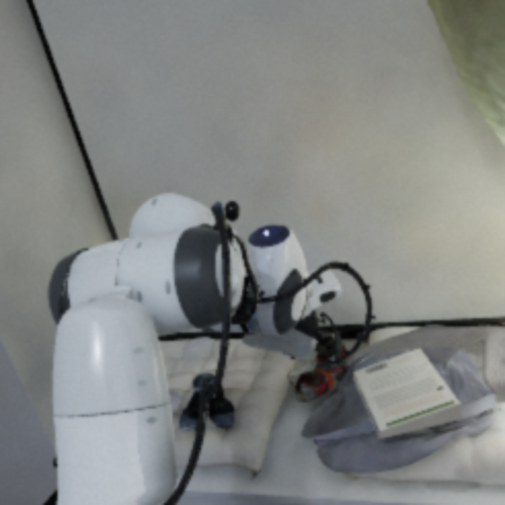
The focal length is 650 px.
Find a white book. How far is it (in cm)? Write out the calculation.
Location: (419, 393)
Opposite edges: (367, 409), (444, 381)
Size in the image = sqrt((444 - 367)^2 + (409 - 381)^2) = 82 px
True size: about 14.0 cm
Distance from the camera = focal length * true size / size in the image = 650 * 14.0 / 82 = 111.0 cm
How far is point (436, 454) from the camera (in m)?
1.10
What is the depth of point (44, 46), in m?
1.39
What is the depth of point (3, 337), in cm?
122.5
